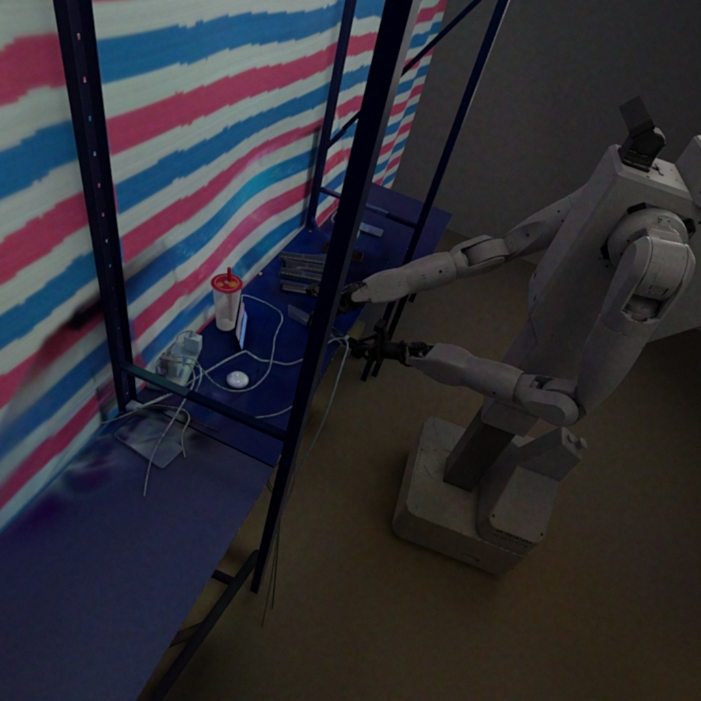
<question>Give me the direct distance from the cup @ (227, 303) to the spot at pixel (382, 463). Report lengths in m. Answer in JSON.</question>
<answer>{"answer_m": 1.14}</answer>
<question>what depth is the spot at pixel (540, 501) at
Report lengths in m. Answer in JSON.</question>
<answer>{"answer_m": 1.79}</answer>
<question>Identify the one closer to the camera: the spot at pixel (382, 463) or the cup @ (227, 303). Answer in JSON.</question>
<answer>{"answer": "cup @ (227, 303)"}</answer>
<question>If I'm looking through this camera, how far away is the spot at pixel (500, 672), in m? Answer in JSON.</question>
<answer>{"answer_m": 1.77}</answer>
<question>Checking: how far is the spot at pixel (502, 626) from my camera right now, in m? Answer in JSON.</question>
<answer>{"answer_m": 1.88}</answer>
